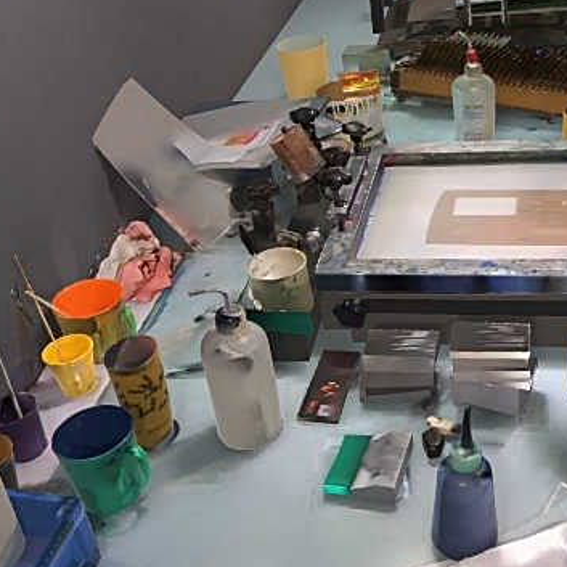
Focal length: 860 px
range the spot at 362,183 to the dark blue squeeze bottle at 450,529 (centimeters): 61.4
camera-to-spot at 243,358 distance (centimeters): 96.9
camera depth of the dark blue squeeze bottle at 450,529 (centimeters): 83.6
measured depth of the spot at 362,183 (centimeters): 130.7
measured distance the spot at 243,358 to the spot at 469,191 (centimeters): 51.0
